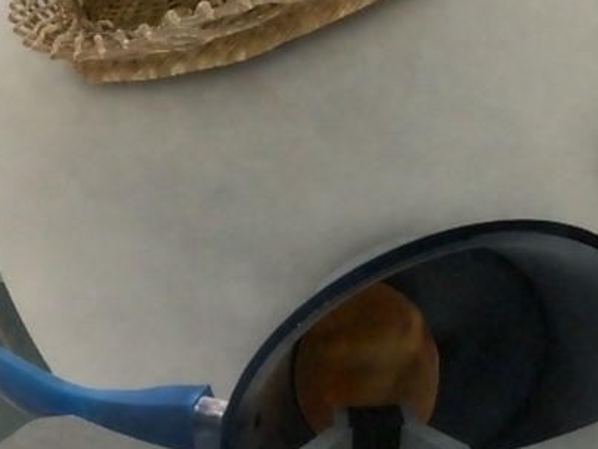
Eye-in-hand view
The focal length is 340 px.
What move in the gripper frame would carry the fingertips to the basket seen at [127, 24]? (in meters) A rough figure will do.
0.15m left, 0.20m up, 0.05m forward

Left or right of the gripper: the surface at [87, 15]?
left

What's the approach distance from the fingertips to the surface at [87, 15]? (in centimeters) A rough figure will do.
about 5cm

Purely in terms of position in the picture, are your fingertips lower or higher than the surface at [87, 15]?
lower

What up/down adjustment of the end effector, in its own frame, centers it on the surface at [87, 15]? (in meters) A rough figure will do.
0.22m up

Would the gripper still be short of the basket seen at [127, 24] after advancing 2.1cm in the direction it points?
yes

